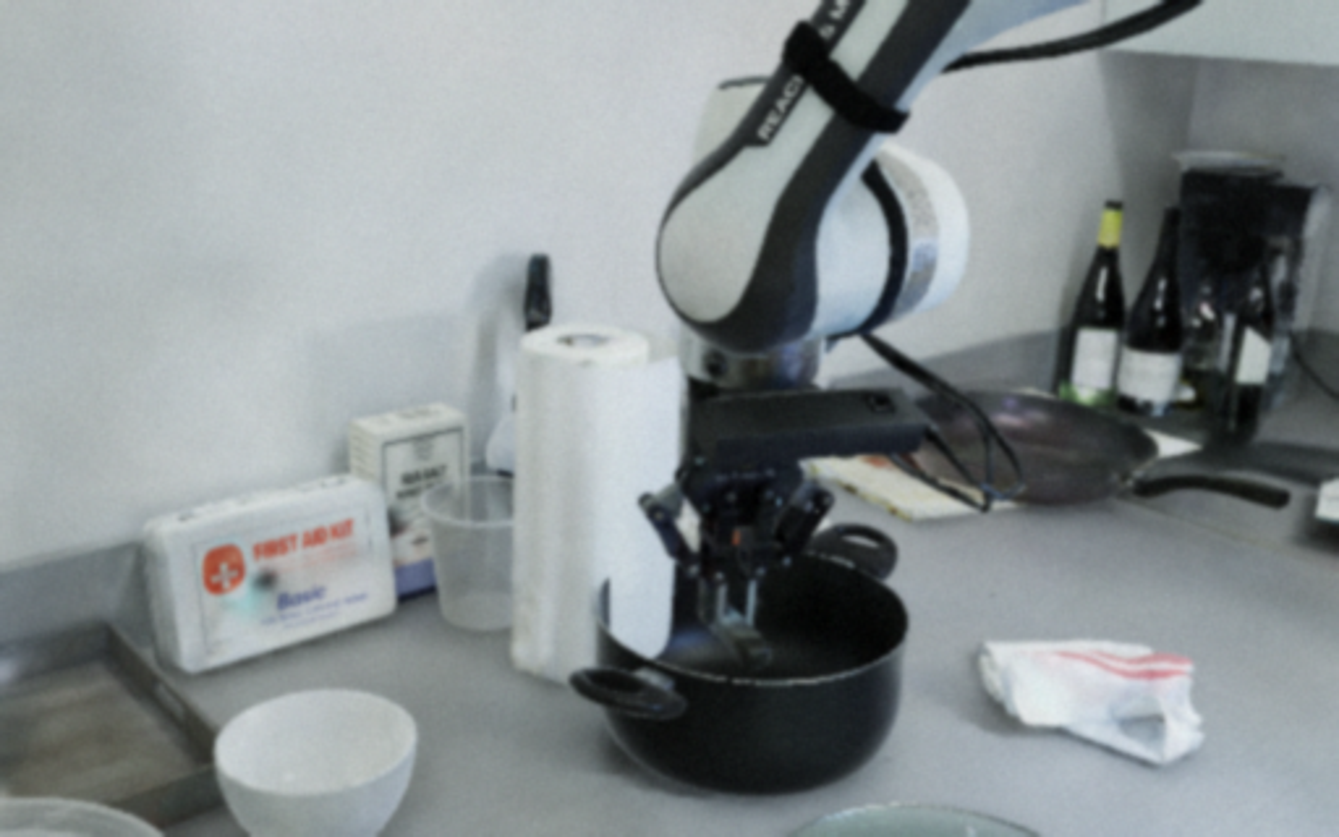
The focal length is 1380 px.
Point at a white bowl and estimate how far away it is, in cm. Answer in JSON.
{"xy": [315, 772], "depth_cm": 97.8}
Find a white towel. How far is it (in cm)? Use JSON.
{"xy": [1031, 673], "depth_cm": 110.2}
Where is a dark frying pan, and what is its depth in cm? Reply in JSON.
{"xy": [1094, 440], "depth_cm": 175.5}
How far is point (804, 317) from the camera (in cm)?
68.2
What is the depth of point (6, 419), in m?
1.083
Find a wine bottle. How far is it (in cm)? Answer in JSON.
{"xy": [1086, 375], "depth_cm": 196.1}
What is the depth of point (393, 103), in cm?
123.4
